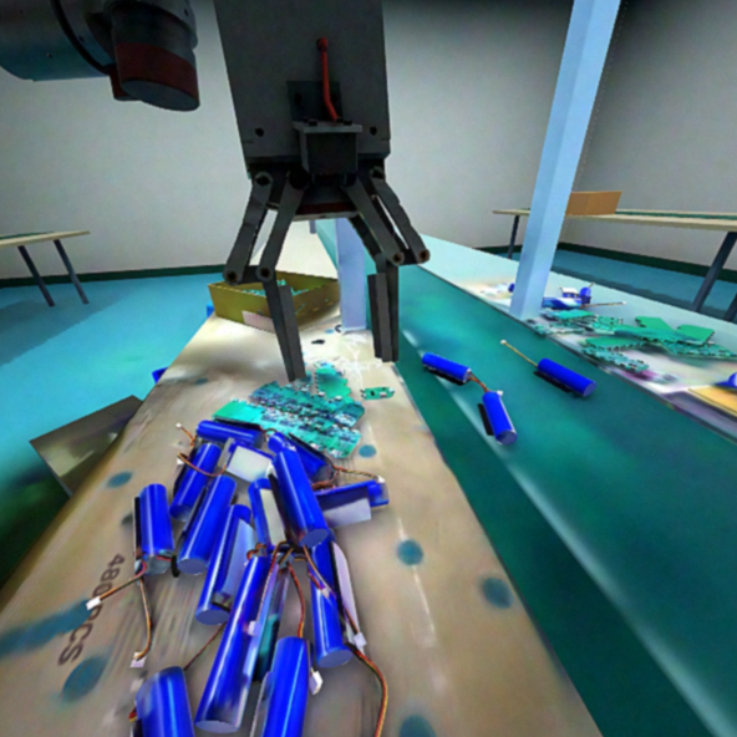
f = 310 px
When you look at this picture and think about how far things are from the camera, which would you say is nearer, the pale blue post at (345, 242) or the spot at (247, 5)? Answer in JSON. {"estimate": "spot at (247, 5)"}
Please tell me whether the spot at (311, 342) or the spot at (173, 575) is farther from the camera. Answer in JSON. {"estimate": "spot at (311, 342)"}
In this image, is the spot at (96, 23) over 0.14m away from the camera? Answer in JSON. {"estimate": true}
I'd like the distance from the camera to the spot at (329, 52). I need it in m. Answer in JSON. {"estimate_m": 0.160}
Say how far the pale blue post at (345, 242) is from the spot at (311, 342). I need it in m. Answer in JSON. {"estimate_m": 0.168}
